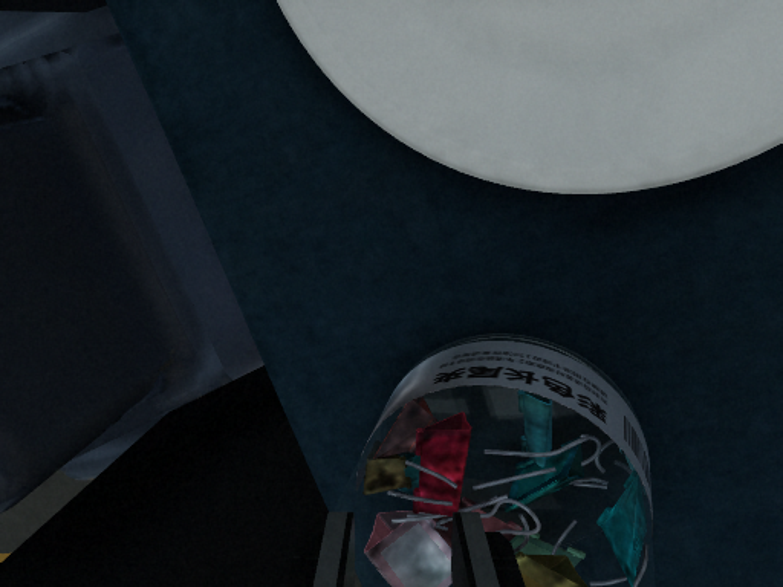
Am I supposed to move up or down in my camera frame to point at pixel <539, 249>?
=> Up
Where do I need to move, side to side and up and down, to be pointing at pixel <89, 231>?
=> Left: 19.3 centimetres, then up: 4.4 centimetres
To aim at pixel <664, 294>, where should the TCP go, across and up or down?
=> Right: 8.7 centimetres, then up: 5.4 centimetres
